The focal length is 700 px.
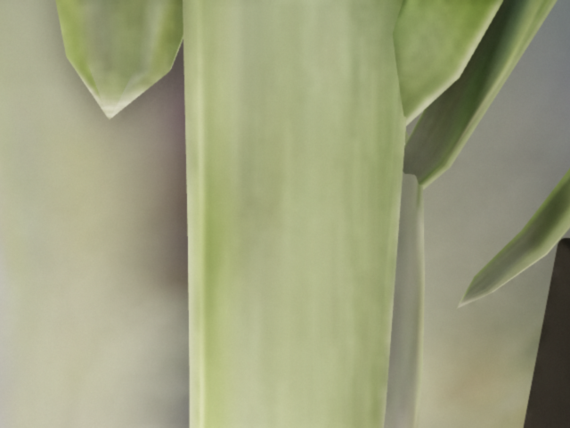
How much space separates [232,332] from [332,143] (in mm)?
23

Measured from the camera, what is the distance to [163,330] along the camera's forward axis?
0.121 meters

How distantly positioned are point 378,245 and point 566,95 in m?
0.053

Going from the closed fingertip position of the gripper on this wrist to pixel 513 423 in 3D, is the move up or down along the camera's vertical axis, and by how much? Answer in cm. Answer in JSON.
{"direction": "down", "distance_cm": 2.9}

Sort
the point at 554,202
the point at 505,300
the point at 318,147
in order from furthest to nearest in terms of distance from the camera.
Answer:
the point at 505,300, the point at 554,202, the point at 318,147

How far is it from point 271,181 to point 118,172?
0.044 meters

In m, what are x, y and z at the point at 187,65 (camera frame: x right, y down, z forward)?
(-0.010, -0.016, 0.074)

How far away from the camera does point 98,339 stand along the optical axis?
0.118 metres

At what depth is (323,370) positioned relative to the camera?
0.077 meters

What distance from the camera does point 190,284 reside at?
80mm

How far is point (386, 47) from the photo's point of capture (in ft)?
0.236

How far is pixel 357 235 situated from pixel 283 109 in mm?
16

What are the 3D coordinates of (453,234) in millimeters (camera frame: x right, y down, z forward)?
(28, 4, 118)

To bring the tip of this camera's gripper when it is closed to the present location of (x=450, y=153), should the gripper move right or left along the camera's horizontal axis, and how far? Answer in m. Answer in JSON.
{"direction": "right", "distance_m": 0.027}

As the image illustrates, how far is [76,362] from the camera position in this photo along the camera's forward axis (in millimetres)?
119

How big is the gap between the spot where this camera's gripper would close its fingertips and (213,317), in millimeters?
14

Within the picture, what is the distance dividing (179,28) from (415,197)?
0.157 feet

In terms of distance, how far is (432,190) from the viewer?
11.5 centimetres

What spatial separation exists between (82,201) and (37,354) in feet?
0.095

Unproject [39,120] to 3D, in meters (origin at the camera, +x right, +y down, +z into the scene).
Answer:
(-0.037, -0.014, 0.104)

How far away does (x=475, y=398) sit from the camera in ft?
0.439

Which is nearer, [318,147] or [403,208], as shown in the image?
[318,147]

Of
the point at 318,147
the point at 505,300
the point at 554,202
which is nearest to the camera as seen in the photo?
the point at 318,147

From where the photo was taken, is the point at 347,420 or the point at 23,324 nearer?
the point at 347,420

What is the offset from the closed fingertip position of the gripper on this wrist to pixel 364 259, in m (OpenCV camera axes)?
(0.011, -0.008, 0.011)

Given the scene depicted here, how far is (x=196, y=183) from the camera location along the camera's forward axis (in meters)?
0.076

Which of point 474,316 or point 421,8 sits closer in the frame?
point 421,8
